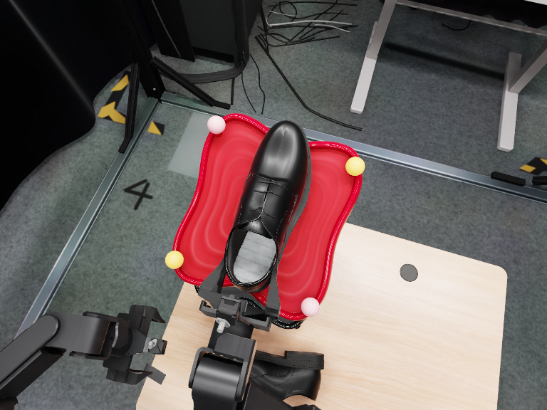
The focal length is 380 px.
A string stretched from the black shoe seen at <266, 233> to the point at <129, 221> would measure 4.6ft.
From where the picture was taken, the point at <5, 96> is about 4.9ft away.
The black shoe seen at <266, 233> sits 1.8ft from the camera.
The segment joining the point at <179, 183> and the point at <507, 141> has a length of 5.4ft.
From the point at <5, 96> to the point at <112, 272> it is 2.7ft.
